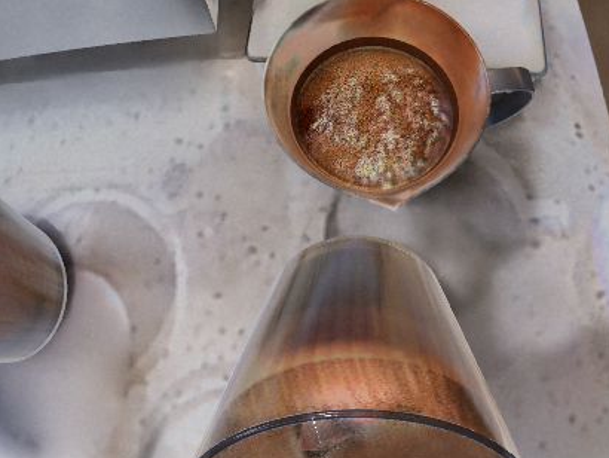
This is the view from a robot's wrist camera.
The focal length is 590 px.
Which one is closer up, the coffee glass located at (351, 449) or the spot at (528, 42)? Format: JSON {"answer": "coffee glass located at (351, 449)"}
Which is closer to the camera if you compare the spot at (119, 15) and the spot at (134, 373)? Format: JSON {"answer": "spot at (119, 15)"}
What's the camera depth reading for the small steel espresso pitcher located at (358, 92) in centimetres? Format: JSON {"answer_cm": 20.4}
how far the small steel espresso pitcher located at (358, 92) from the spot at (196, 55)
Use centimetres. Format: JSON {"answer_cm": 8.5}
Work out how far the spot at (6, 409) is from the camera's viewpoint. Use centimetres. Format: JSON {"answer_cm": 21.7}
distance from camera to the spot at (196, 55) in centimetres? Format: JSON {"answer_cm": 24.8}
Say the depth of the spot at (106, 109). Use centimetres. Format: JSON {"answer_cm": 24.5}
